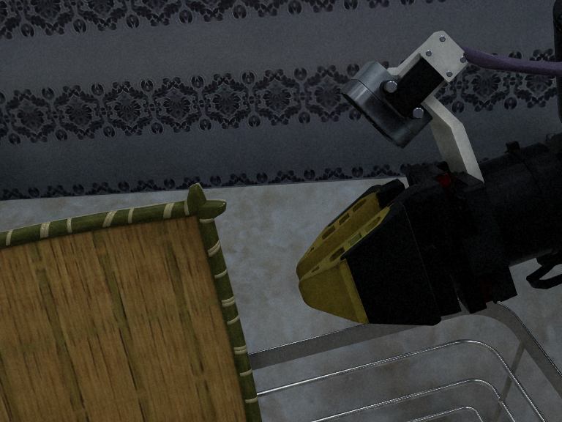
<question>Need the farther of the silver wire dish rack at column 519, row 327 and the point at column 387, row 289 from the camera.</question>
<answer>The silver wire dish rack at column 519, row 327</answer>
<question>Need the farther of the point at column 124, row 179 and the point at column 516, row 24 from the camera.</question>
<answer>The point at column 124, row 179</answer>
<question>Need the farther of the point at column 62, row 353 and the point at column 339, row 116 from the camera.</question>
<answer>The point at column 339, row 116</answer>
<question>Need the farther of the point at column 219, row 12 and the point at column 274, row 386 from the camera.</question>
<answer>The point at column 219, row 12</answer>
